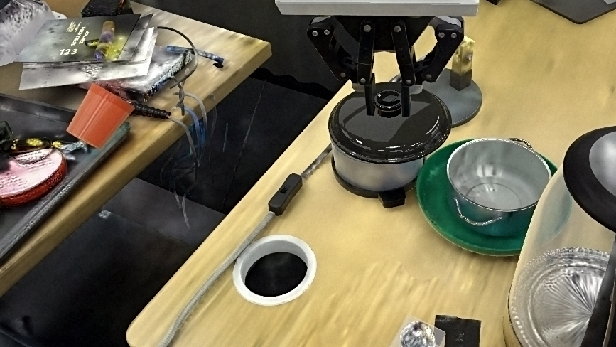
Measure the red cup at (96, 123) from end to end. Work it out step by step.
Physical size ~ 8.5 cm
Edge pixels: (86, 142), (114, 94)
Size in pixels = sqrt((114 - 86)**2 + (142 - 94)**2) = 56 px
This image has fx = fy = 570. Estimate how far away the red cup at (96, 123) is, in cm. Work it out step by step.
Depth = focal length * physical size / size in pixels = 570 * 8.5 / 56 = 86.5 cm
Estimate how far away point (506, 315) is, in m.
0.552
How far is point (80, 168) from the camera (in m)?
0.886
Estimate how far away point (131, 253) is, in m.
1.538
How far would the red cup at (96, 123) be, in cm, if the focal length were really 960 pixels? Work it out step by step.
Depth = focal length * physical size / size in pixels = 960 * 8.5 / 56 = 145.7 cm
